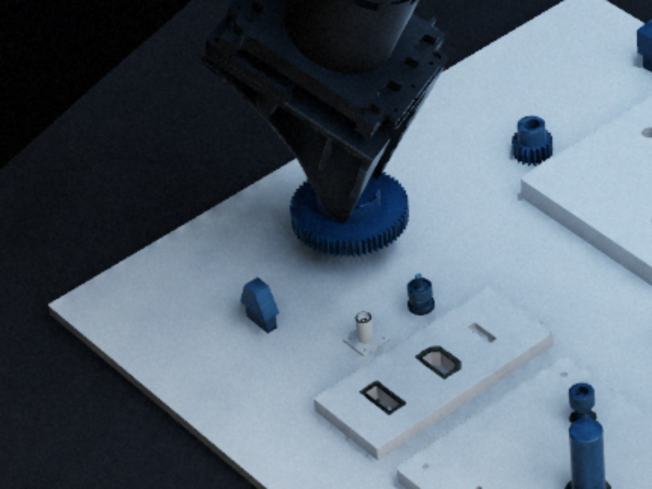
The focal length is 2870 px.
- the small blue stepped cylinder @ (x=423, y=299) camera distance: 5 feet
- range to the blue peg @ (x=593, y=486): 4 feet
- range to the surface at (x=319, y=372): 5 feet
- the small blue upright block @ (x=267, y=308) distance from lens: 5 feet
